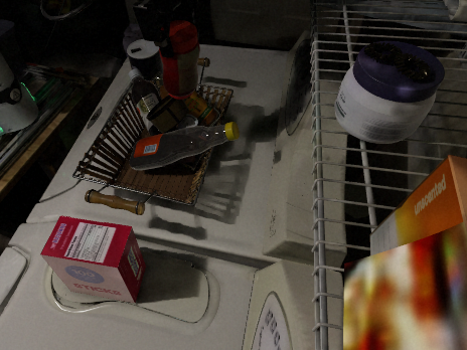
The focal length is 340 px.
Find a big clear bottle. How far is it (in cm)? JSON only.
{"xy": [165, 155], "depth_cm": 70.0}
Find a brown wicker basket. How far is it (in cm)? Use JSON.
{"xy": [163, 182], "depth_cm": 75.9}
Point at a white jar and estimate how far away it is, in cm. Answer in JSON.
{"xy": [354, 111], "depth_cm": 39.0}
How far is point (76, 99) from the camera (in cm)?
122.2
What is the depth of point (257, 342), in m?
0.51
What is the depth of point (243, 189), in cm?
74.8
